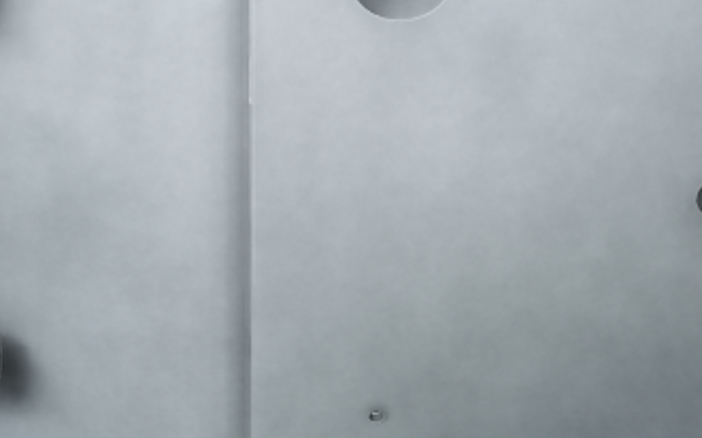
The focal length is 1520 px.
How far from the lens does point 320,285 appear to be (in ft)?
0.917

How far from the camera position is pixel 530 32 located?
0.820 feet

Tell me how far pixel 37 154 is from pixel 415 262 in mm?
72

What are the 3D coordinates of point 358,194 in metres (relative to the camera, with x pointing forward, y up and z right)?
(0.268, 0.004, 0.001)

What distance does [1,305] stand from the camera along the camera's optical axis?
297mm

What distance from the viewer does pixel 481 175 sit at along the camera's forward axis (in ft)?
0.874

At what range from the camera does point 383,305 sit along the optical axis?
0.928 ft

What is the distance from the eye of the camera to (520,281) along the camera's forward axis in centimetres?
28.1

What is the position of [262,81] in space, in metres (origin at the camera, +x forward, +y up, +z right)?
(0.253, 0.023, -0.015)

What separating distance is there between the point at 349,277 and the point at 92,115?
0.181 ft

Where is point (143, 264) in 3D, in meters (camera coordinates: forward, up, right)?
(0.292, -0.009, -0.040)

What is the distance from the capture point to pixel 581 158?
0.870ft

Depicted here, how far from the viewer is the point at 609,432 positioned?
0.304 m

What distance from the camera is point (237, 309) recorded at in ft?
0.984

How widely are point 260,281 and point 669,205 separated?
7.4 centimetres
